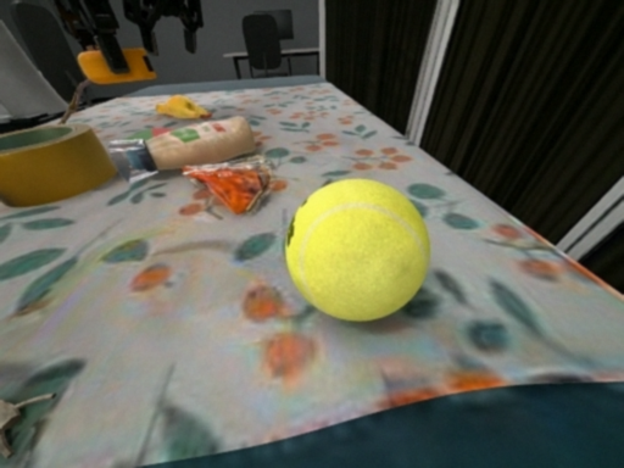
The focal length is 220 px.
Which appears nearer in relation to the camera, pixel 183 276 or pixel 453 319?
pixel 453 319

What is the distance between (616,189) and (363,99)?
106.3 cm

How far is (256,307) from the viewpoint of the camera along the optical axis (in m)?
0.12

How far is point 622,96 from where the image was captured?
0.34 m

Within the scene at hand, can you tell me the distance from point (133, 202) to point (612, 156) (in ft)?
2.27

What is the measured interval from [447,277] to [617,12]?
55.6cm

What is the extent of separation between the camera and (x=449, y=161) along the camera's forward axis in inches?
26.65

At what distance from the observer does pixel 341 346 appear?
10.6 cm

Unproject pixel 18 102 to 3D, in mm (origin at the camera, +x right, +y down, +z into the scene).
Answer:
(-689, -308, 516)

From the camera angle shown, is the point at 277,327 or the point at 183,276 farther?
the point at 183,276

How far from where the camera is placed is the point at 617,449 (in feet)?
0.25

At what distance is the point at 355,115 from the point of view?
16.63 inches

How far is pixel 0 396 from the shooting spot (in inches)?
3.81

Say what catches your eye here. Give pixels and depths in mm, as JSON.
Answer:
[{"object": "orange snack bag", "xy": [240, 198], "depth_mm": 191}, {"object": "yellow green tennis ball", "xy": [371, 260], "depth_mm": 75}, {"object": "beige rope", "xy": [65, 117], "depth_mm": 316}, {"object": "cream mayonnaise bottle", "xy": [189, 151], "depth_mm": 241}, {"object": "yellow rubber chicken toy", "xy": [184, 106], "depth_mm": 445}]

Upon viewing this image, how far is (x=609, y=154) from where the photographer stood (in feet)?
1.19

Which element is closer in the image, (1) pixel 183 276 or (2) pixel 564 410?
(2) pixel 564 410

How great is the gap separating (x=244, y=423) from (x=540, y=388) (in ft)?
0.40

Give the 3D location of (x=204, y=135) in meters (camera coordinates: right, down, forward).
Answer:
(-0.121, -0.110, 0.246)
